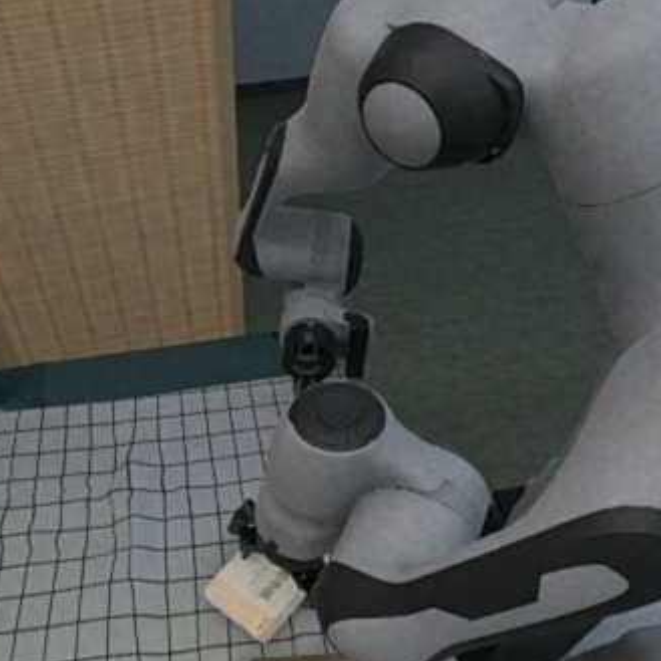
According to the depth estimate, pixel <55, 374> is 38.7 in from the camera.
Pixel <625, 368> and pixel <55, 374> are 35.6 in apart.
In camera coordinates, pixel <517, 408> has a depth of 79.1 in.
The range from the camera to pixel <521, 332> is 90.6 in.
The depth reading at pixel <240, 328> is 60.1 in.
